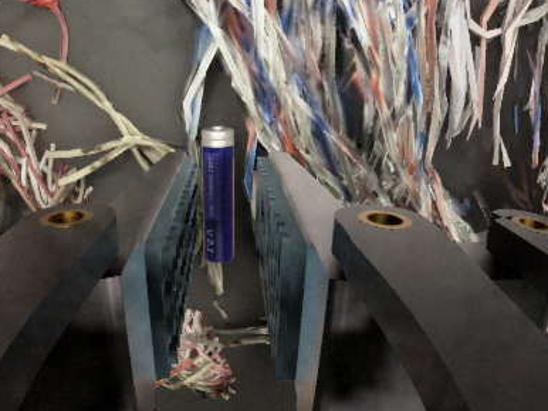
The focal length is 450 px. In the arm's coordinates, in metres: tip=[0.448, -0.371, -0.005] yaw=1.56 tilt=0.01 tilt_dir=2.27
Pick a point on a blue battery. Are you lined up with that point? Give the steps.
Blue battery: pixel (216, 195)
Where the gripper would land: (227, 174)
Offset right in the picture ≈ -0.003 m
Offset up in the picture ≈ -0.007 m
Picture right, in the arm's axes = (cos(yaw), sin(yaw)) = (cos(1.56), sin(1.56)) = (0.011, 1.000)
Picture up, in the arm's axes = (-sin(yaw), cos(yaw)) = (-1.000, 0.011)
Move = offset right · picture right + offset up · picture up = -0.003 · (0.011, 1.000) + (-0.007) · (-1.000, 0.011) = (0.007, -0.003) m
Goal = tip + move = (0.448, -0.371) + (0.007, -0.003) = (0.455, -0.374) m
Length of the move = √(0.007² + (-0.003)²) = 0.008 m
Lined up (within 0.02 m)? 0.008 < 0.02, so yes
